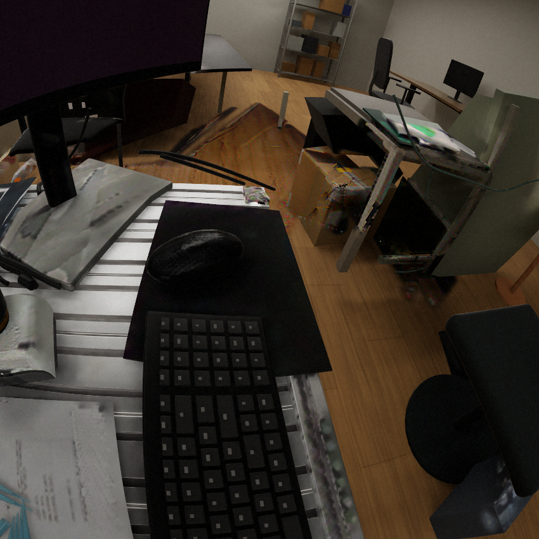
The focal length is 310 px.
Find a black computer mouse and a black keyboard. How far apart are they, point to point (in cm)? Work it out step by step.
Black computer mouse: at (190, 263), depth ~ 31.0 cm
Black keyboard: at (246, 474), depth ~ 19.1 cm
Gap across the image ~ 16.6 cm
Depth gap = 31.0 - 19.1 = 11.9 cm
Straight-line distance = sqrt(gap across the image**2 + depth gap**2) = sqrt(16.6**2 + 11.9**2) = 20.4 cm
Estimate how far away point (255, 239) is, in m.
0.40
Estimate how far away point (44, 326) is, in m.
0.22
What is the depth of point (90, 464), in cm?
17.8
